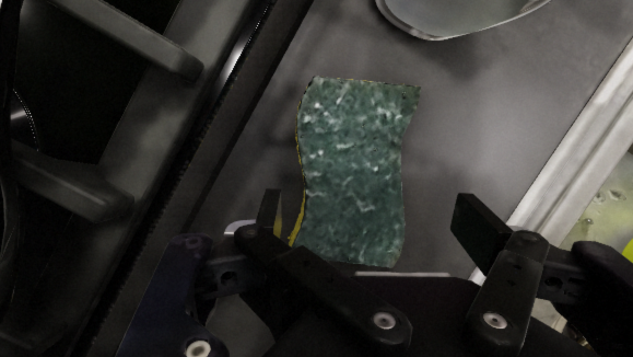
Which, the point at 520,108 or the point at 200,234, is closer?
the point at 200,234

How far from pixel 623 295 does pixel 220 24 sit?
15.4cm

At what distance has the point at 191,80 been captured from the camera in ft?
0.385

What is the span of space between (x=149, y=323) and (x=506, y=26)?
24.5cm

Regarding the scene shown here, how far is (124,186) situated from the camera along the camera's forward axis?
0.124m

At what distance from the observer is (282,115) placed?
0.212 meters

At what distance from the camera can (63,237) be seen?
12.5 cm

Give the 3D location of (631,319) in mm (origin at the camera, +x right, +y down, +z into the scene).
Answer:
(89, 40, 93)

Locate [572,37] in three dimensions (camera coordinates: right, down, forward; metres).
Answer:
(0.163, -0.090, 0.213)

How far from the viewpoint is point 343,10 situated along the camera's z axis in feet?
0.671

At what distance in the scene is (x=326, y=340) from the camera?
0.251 ft

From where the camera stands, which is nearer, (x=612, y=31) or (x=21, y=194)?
(x=21, y=194)

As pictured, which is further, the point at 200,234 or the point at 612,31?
the point at 612,31

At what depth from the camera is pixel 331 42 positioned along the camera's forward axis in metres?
0.207

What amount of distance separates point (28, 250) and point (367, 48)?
0.229 meters

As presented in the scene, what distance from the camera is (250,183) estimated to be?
217 millimetres

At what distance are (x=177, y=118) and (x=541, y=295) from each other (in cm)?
14.7
